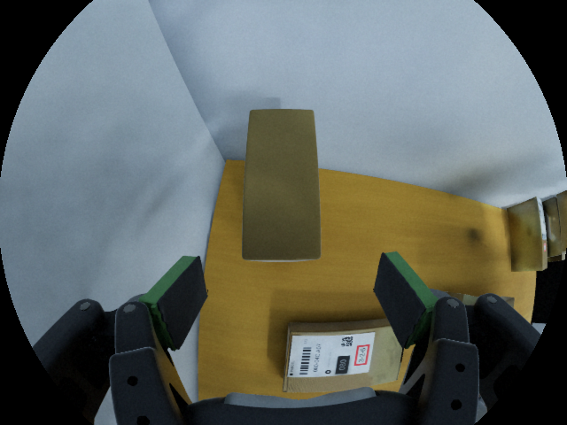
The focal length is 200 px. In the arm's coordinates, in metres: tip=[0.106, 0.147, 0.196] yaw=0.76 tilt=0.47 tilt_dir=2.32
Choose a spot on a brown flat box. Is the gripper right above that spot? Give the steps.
Brown flat box: pixel (321, 354)
Spot straight below the gripper: (285, 265)
Offset right in the picture ≈ 0.053 m
Offset up in the picture ≈ -0.140 m
Picture right, in the arm's axes = (cos(yaw), sin(yaw)) = (cos(0.76), sin(0.76)) = (0.725, 0.689)
Picture up, in the arm's axes = (-sin(yaw), cos(yaw)) = (-0.689, 0.725)
Move = offset right × picture right + offset up × picture up = 0.053 × (0.725, 0.689) + (-0.140) × (-0.689, 0.725) = (0.135, -0.065) m
New position = tip + move = (0.106, 0.147) + (0.135, -0.065) = (0.241, 0.082) m
Length of the move = √(0.135² + (-0.065)²) = 0.150 m
Lined up (within 0.02 m)? 0.150 ≥ 0.02, so no
